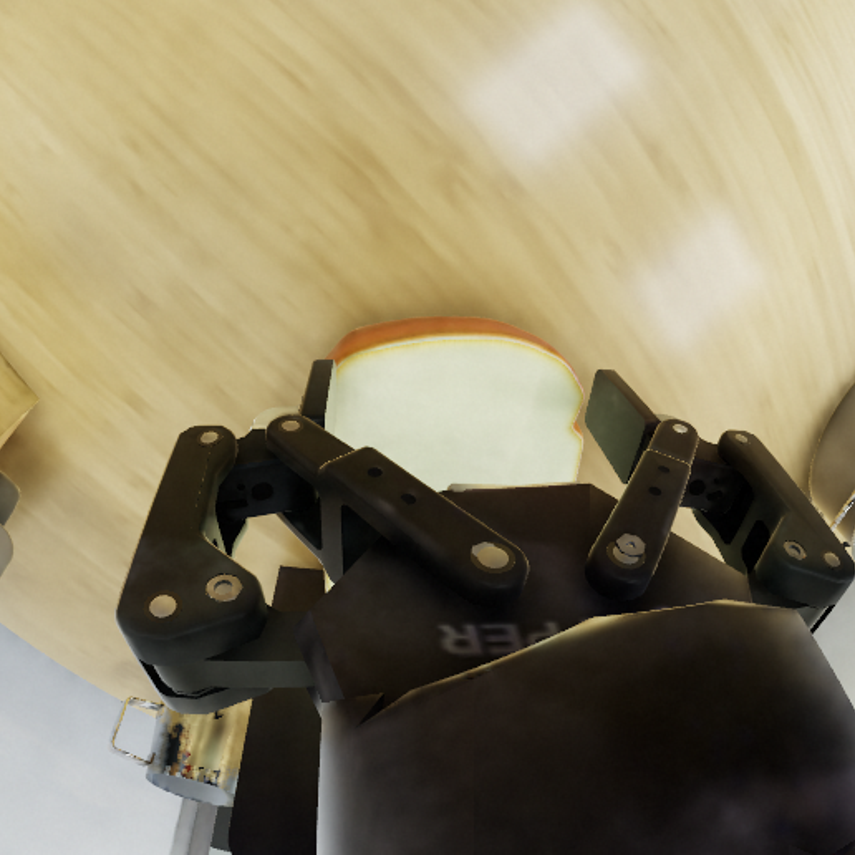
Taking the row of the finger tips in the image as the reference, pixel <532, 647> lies below it.
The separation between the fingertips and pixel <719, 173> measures 13.1 centimeters.
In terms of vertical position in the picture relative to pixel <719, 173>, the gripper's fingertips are further down.
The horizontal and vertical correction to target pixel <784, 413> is 18.2 centimeters right and 3.2 centimeters down.
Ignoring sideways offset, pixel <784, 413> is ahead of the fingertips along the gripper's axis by 1.6 centimeters.
